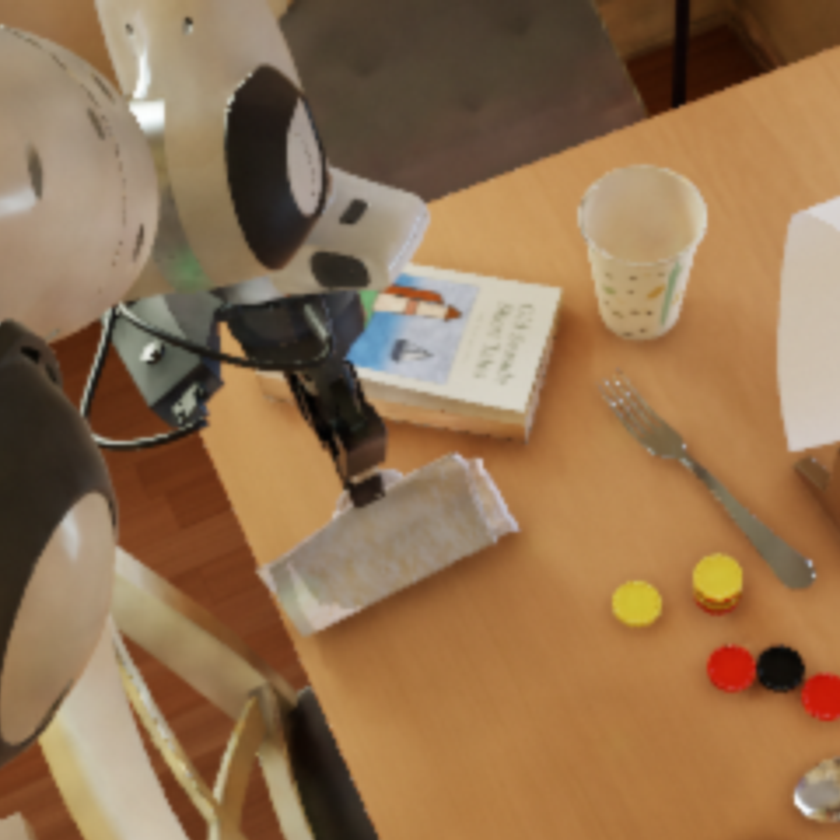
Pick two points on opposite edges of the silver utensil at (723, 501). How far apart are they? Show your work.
Real span ≈ 21.4 cm
Endpoints: (602, 378), (808, 587)
Span in pixels = √((808 - 602)² + (587 - 378)²) = 293 px
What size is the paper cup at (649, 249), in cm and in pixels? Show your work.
Real span ≈ 12.0 cm
Endpoints: (630, 168), (669, 328)
Span in pixels = √((669 - 630)² + (328 - 168)²) = 165 px
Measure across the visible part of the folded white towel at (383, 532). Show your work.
Real span ≈ 16.0 cm
Endpoints: (269, 591), (489, 479)
Span in pixels = √((489 - 269)² + (591 - 479)²) = 247 px
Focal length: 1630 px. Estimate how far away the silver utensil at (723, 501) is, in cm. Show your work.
Distance = focal length · real span / span in pixels = 1630 · 21.4 / 293 = 119.1 cm
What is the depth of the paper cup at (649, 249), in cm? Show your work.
Distance = focal length · real span / span in pixels = 1630 · 12.0 / 165 = 118.5 cm
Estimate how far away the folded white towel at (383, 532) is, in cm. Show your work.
Distance = focal length · real span / span in pixels = 1630 · 16.0 / 247 = 105.6 cm
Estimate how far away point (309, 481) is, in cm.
115.4
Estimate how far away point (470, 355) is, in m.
1.163
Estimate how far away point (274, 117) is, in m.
0.756
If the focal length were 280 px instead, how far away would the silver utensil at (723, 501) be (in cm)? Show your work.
Distance = focal length · real span / span in pixels = 280 · 21.4 / 293 = 20.5 cm
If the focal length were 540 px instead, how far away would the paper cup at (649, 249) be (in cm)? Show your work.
Distance = focal length · real span / span in pixels = 540 · 12.0 / 165 = 39.3 cm
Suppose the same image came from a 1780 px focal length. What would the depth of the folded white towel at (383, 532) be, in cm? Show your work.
Distance = focal length · real span / span in pixels = 1780 · 16.0 / 247 = 115.3 cm
